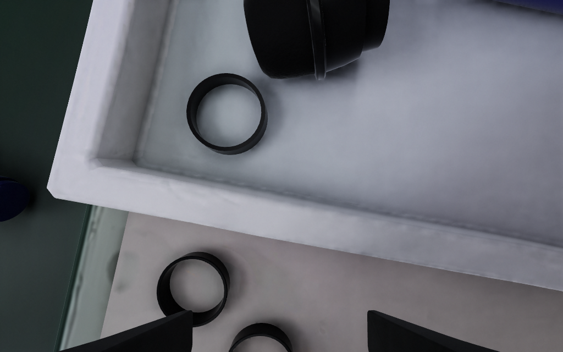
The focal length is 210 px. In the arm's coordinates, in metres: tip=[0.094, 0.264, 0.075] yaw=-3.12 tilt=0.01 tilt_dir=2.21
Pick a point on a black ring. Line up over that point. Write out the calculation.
Black ring: pixel (254, 329)
Spot straight below the gripper: (280, 260)
Error right in the image ≈ -0.017 m
Error up in the image ≈ -0.041 m
Image right, in the arm's axes = (cos(yaw), sin(yaw)) = (cos(-3.12), sin(-3.12)) = (-1.000, -0.022)
Image up, in the arm's axes = (-sin(yaw), cos(yaw)) = (0.022, -1.000)
Move = error right * image right + error up * image up = -0.017 * (-1.000, -0.022) + (-0.041) * (0.022, -1.000) = (0.016, 0.041) m
Target = tip + move = (0.094, 0.264) + (0.016, 0.041) = (0.110, 0.305) m
Length of the move = sqrt(0.016^2 + 0.041^2) = 0.044 m
Lined up already (within 0.02 m)? 0.044 >= 0.02, so no
